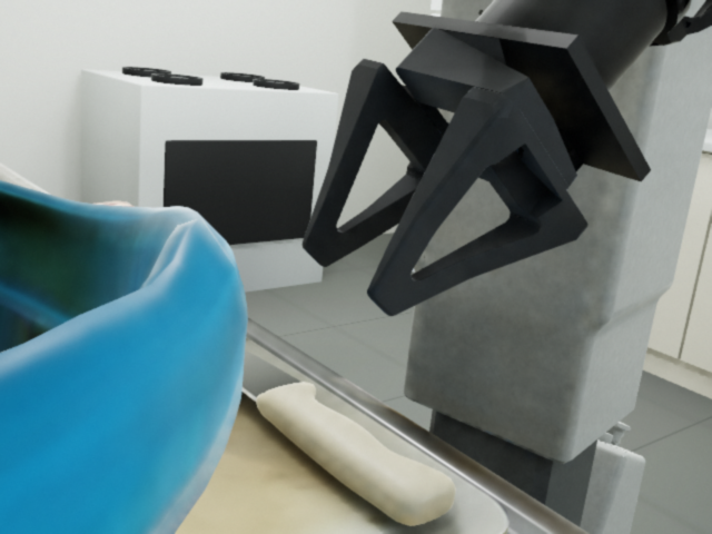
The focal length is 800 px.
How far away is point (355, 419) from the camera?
46.7 centimetres

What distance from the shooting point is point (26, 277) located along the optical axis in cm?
33.0

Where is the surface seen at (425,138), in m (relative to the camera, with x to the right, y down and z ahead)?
(0.029, -0.053, 0.326)

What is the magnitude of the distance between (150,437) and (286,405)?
0.31 m

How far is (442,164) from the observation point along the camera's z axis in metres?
0.26

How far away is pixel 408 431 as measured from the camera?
473 mm

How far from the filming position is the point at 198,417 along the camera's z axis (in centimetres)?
14.7

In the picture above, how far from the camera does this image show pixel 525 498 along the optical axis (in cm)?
41.5

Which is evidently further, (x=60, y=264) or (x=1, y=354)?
(x=60, y=264)

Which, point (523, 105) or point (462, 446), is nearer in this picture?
point (523, 105)

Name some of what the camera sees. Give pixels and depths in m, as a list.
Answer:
- knife (382, 476): 0.372 m

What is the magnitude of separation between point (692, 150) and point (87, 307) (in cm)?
52.2

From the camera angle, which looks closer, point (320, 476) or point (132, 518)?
point (132, 518)

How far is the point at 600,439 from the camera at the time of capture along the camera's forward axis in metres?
0.95

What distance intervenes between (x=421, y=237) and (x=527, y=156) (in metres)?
0.04

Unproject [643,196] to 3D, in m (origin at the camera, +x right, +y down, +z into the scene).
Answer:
(0.211, -0.052, 0.583)

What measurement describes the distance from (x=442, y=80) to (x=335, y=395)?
26.3cm

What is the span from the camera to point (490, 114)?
0.25 m
